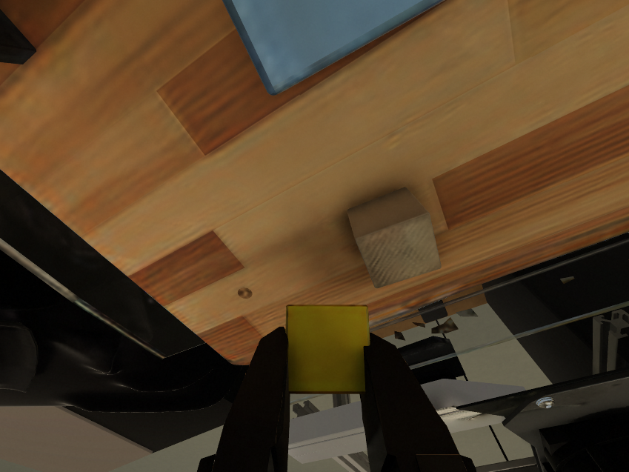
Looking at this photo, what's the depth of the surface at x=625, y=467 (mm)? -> about 161 millimeters
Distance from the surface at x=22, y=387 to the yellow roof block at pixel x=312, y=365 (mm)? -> about 295 millimeters
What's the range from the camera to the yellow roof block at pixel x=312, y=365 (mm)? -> about 87 millimeters
